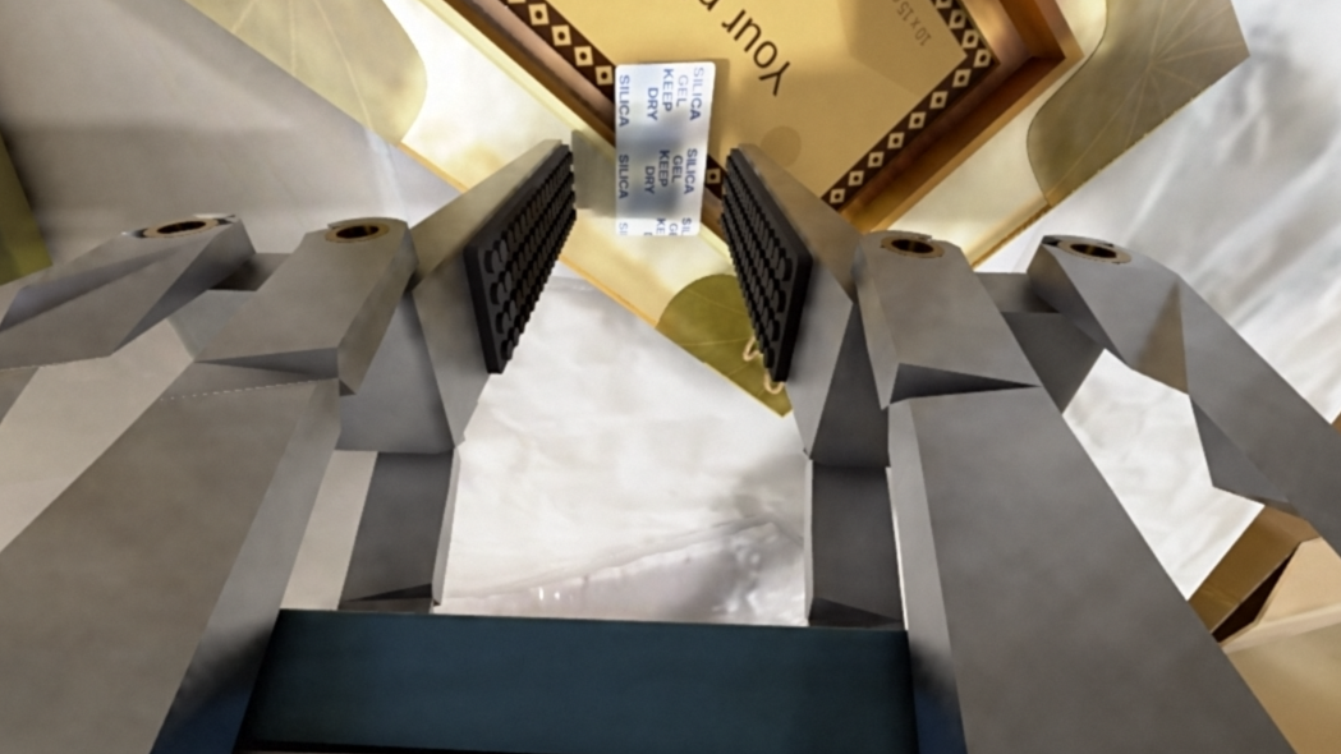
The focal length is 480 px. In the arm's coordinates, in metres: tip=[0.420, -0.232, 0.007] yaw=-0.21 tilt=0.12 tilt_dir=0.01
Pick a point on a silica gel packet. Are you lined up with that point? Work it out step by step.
Silica gel packet: pixel (665, 93)
Going straight down, the gripper lands at: (644, 176)
Gap right in the picture ~ 0.005 m
Gap up in the picture ~ 0.020 m
Picture right, in the arm's axes = (cos(yaw), sin(yaw)) = (cos(-0.21), sin(-0.21)) = (0.978, -0.208)
Picture up, in the arm's axes = (-sin(yaw), cos(yaw)) = (0.208, 0.978)
Move = gap right * picture right + gap up * picture up = 0.005 * (0.978, -0.208) + 0.020 * (0.208, 0.978) = (0.009, 0.019) m
New position = tip + move = (0.420, -0.232) + (0.009, 0.019) = (0.429, -0.213) m
Distance to move = sqrt(0.009**2 + 0.019**2) = 0.021 m
Lined up (within 0.02 m)? 0.021 >= 0.02, so no
